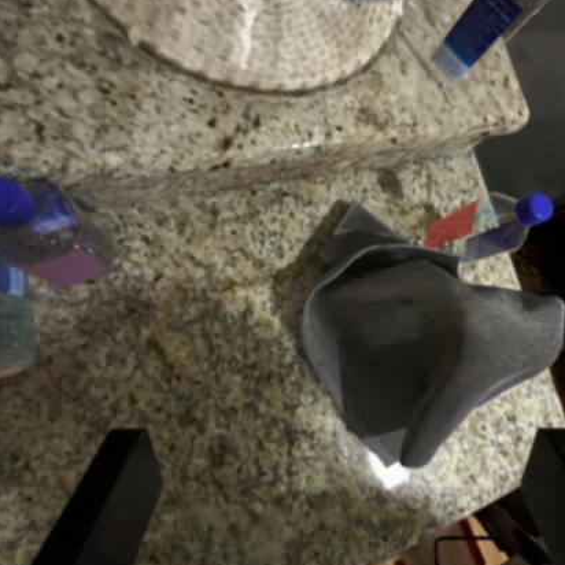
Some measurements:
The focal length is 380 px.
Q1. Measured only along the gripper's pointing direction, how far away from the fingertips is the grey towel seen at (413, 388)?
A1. 0.274 meters

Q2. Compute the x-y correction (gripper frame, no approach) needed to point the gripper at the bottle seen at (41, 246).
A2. left by 0.216 meters, down by 0.039 meters

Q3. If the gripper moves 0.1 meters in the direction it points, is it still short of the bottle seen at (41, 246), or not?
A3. yes

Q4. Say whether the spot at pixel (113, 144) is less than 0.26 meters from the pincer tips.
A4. no

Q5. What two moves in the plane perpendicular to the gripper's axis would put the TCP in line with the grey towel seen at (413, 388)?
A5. right by 0.105 meters, down by 0.272 meters

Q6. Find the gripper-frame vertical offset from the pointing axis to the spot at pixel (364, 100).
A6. up by 0.048 meters

